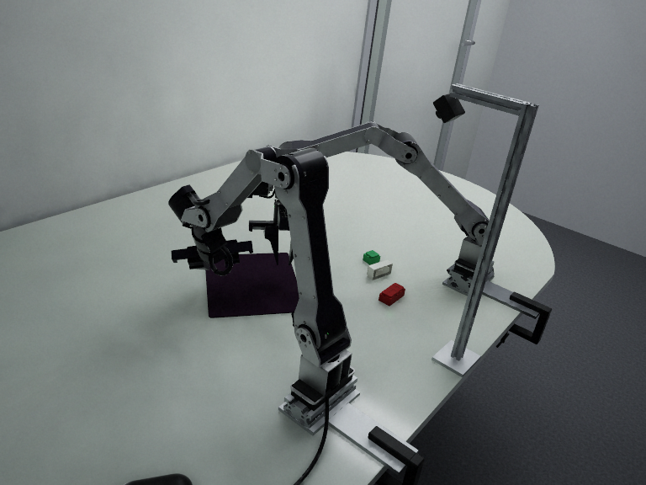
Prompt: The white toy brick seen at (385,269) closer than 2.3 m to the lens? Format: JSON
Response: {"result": true}

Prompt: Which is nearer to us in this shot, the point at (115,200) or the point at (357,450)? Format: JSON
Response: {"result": "point at (357,450)"}

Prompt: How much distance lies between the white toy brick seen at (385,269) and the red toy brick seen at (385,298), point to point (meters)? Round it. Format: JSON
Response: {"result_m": 0.12}

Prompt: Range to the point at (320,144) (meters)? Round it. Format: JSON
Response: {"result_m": 1.15}

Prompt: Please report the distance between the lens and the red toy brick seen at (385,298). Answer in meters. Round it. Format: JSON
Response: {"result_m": 1.24}

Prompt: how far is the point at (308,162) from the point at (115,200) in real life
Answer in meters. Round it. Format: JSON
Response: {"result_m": 0.95}

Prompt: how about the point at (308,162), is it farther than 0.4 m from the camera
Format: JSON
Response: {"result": true}

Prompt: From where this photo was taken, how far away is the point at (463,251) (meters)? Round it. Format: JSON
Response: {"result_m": 1.32}

